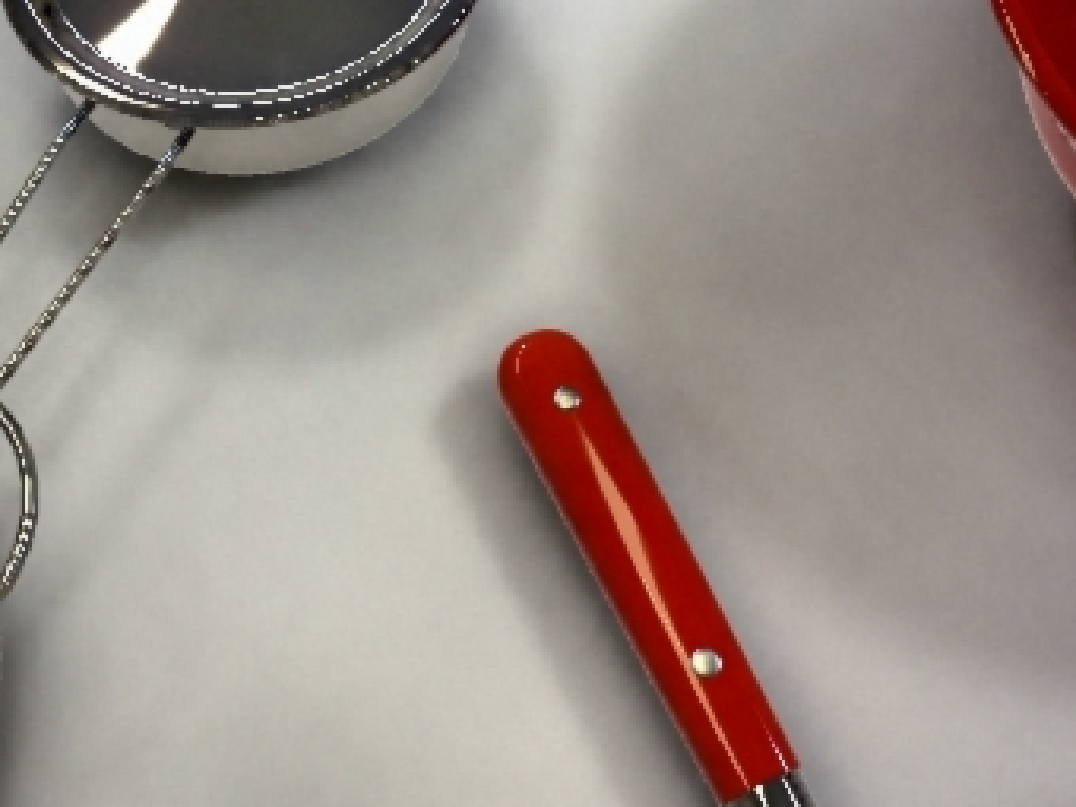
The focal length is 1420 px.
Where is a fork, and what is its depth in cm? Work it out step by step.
Location: (716, 735)
Endpoints: (626, 632), (710, 588)
Size in pixels = sqrt((710 - 626)**2 + (632 - 588)**2) = 95 px
Physical size ~ 1.5 cm
Distance from the camera = focal length * physical size / size in pixels = 1420 * 1.5 / 95 = 22.4 cm
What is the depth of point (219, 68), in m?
0.268
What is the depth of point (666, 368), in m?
0.263
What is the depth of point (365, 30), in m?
0.273
